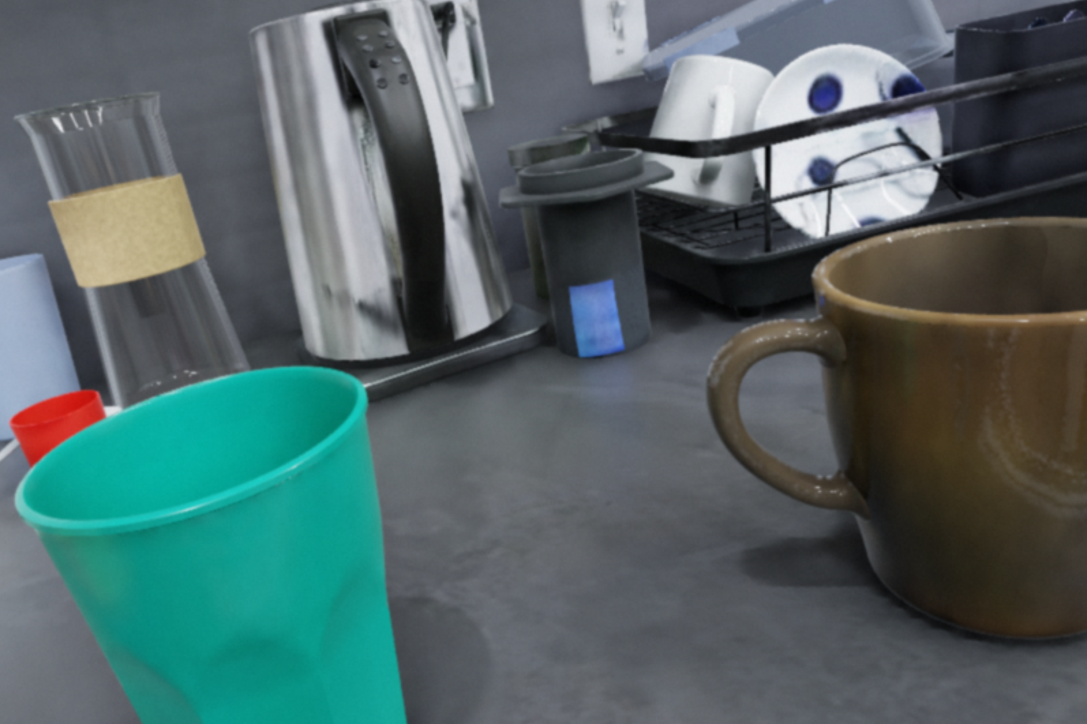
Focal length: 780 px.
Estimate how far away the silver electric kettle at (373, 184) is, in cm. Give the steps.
Real size ≈ 22.1 cm
Edge pixels: (329, 4), (418, 361)
Size in the image = √((418 - 329)² + (361 - 4)²) = 368 px
Distance = focal length × real size / size in the image = 780 × 22.1 / 368 = 46.8 cm
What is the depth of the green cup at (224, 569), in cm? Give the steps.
Real size ≈ 7.4 cm
Edge pixels: (67, 588), (383, 550)
Size in the image = √((383 - 67)² + (588 - 550)²) = 318 px
Distance = focal length × real size / size in the image = 780 × 7.4 / 318 = 18.2 cm
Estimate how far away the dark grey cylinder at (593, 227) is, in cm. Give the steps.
Real size ≈ 14.0 cm
Edge pixels: (580, 154), (617, 355)
Size in the image = √((617 - 580)² + (355 - 154)²) = 204 px
Distance = focal length × real size / size in the image = 780 × 14.0 / 204 = 53.5 cm
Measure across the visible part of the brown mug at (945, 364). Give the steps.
Real size ≈ 12.9 cm
Edge pixels: (945, 223), (945, 621)
Size in the image = 621 - 223 = 398 px
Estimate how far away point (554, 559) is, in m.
0.309
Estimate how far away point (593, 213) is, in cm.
47.2
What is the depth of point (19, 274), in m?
0.543
